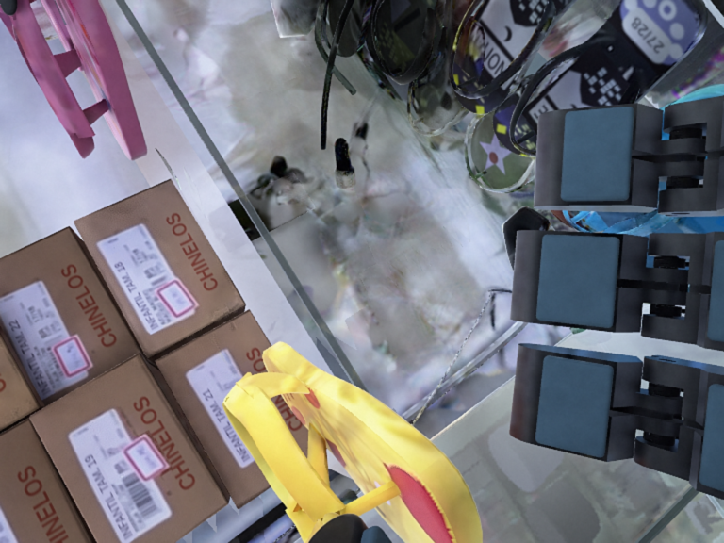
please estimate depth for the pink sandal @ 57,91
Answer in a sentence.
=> I'd estimate 0.262m.
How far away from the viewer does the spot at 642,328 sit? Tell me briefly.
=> Around 0.135m.
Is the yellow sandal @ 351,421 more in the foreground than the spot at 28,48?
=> yes
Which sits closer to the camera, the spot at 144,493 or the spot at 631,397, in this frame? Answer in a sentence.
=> The spot at 631,397 is nearer the lens.
